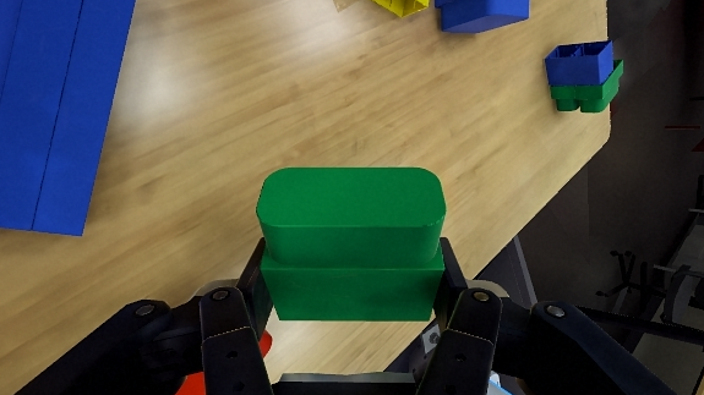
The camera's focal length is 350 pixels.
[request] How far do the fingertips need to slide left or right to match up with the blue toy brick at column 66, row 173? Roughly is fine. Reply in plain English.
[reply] Taken left-right from the claw, the blue toy brick at column 66, row 173 is located 14 cm left.
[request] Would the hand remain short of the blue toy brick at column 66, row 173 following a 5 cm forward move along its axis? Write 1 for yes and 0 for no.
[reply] 0
